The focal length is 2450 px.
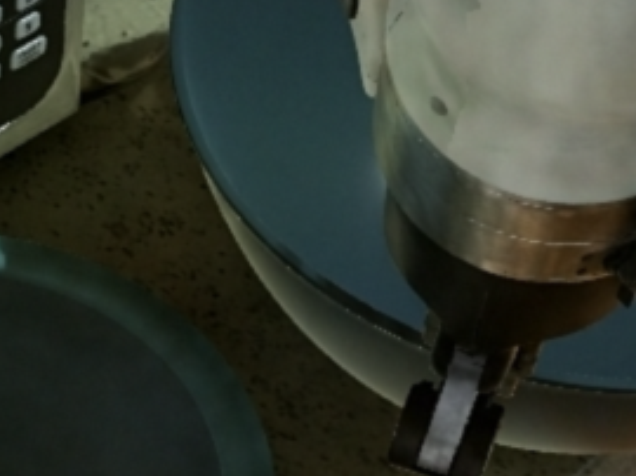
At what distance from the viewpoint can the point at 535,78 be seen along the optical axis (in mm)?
523

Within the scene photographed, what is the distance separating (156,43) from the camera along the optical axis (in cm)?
101.8

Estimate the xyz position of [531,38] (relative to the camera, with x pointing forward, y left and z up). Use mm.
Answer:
(511, -45, 42)

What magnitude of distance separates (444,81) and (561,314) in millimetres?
111

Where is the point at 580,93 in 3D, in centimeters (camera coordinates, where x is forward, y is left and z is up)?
(52.3, -5.6, 3.1)

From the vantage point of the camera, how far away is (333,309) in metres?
0.79

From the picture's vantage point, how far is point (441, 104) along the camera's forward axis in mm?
568

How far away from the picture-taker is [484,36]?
52.0 centimetres

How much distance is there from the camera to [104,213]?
958 mm

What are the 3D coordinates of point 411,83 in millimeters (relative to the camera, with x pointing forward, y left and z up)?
(572, -22, 36)

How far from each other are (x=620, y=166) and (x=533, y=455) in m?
0.36

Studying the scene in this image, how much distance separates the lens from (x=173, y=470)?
2.789 feet

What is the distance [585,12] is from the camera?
497mm

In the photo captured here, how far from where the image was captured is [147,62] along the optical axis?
3.315 ft
